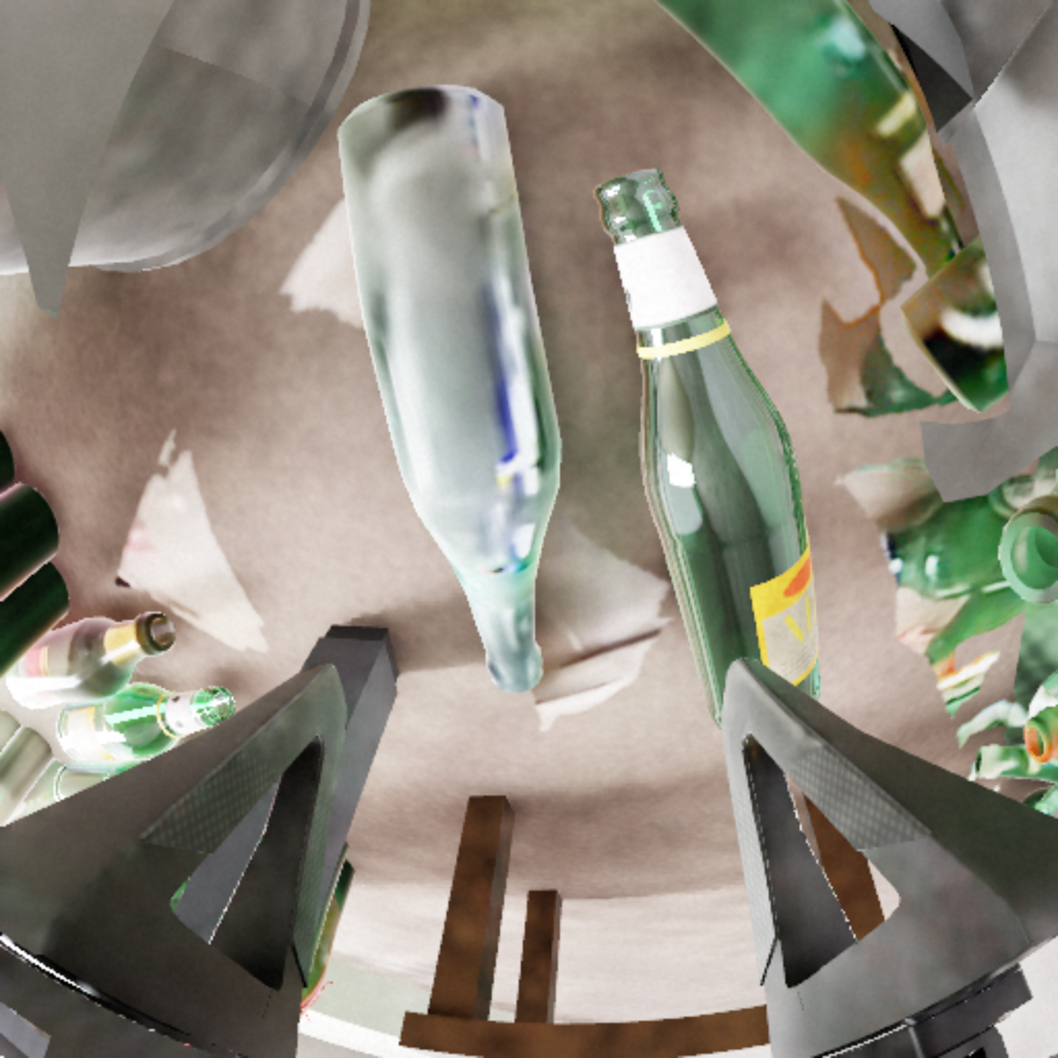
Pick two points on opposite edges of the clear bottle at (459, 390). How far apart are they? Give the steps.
Actual size ≈ 6.3 cm
Edge pixels: (382, 404), (549, 375)
Size in the image = √((549 - 382)² + (404 - 375)²) = 169 px
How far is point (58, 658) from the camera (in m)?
0.30
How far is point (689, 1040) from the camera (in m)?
0.18
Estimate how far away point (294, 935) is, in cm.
6.6
